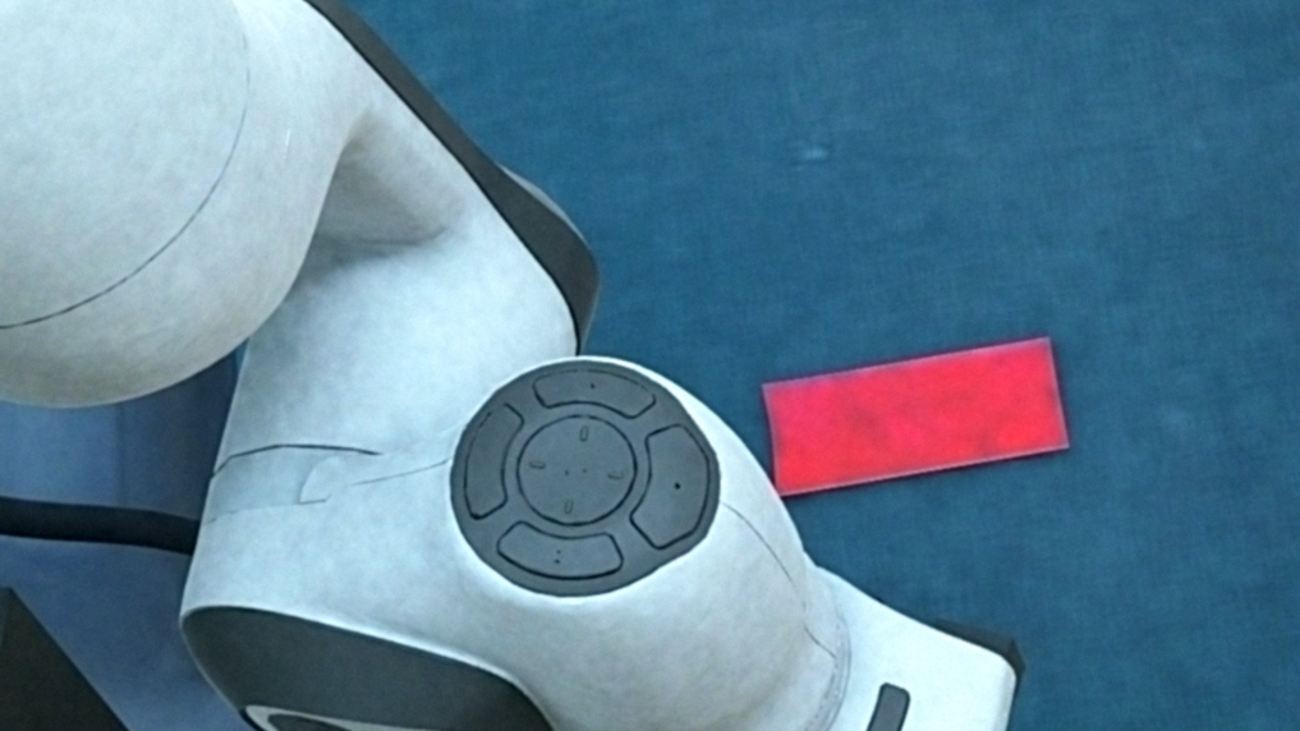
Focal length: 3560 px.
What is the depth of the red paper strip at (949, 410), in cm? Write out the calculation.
Physical size ≈ 10.8 cm
Opposite edges: (773, 440), (1058, 392)
Size in the image = sqrt((1058 - 773)^2 + (440 - 392)^2) = 289 px
Depth = focal length * physical size / size in the image = 3560 * 10.8 / 289 = 133.0 cm
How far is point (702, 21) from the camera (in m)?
1.422
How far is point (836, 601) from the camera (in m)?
1.064
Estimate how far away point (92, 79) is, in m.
0.746
